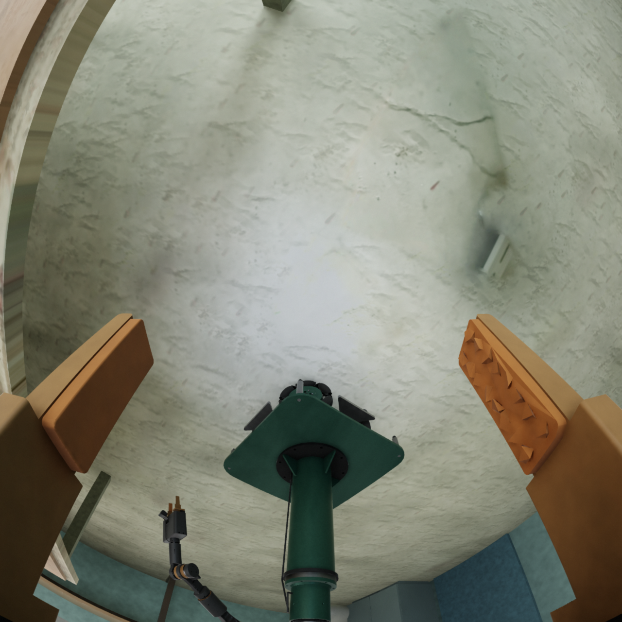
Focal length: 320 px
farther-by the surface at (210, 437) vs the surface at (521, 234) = 36 cm
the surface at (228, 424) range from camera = 126 cm
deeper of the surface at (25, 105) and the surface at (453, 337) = the surface at (453, 337)
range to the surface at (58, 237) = 95 cm
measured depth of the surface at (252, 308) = 105 cm
